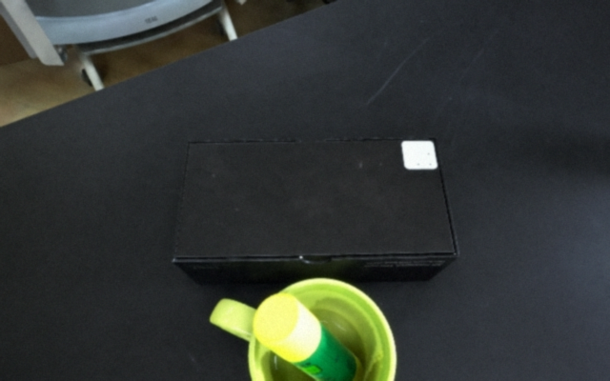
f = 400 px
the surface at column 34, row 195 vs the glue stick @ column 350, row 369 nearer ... glue stick @ column 350, row 369
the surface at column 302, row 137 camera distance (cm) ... 40.8
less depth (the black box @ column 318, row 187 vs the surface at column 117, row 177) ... black box @ column 318, row 187
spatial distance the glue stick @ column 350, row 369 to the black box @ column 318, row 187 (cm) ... 12.9
